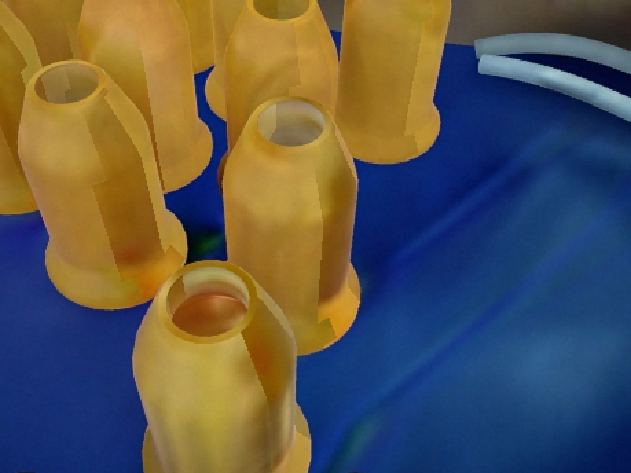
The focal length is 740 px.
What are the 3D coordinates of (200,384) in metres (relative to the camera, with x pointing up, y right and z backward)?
(-0.021, -0.017, -0.106)

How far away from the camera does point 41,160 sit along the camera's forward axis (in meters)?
0.14

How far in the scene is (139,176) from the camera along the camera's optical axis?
149mm

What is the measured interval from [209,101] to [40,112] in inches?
3.23

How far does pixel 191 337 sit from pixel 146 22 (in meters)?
0.09

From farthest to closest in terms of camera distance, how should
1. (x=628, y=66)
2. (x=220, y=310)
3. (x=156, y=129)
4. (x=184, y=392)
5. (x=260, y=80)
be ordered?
(x=628, y=66), (x=156, y=129), (x=260, y=80), (x=220, y=310), (x=184, y=392)

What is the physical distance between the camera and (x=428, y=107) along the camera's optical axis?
7.83 inches

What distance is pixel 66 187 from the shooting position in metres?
0.14

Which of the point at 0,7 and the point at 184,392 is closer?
the point at 184,392

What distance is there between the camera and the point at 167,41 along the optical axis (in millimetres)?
164

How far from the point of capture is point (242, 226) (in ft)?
0.46

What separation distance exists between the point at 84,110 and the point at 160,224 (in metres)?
0.04

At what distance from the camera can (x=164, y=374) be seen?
0.352ft

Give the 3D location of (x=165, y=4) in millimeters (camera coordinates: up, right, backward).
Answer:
(52, -34, -162)

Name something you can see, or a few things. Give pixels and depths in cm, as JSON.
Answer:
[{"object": "white cables", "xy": [593, 47], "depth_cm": 21.6}, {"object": "yellow hollow tapered cylinder", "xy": [382, 47], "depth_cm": 17.7}]

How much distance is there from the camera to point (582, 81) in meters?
0.21

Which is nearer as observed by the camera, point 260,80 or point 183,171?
point 260,80

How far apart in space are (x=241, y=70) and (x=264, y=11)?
1.5cm
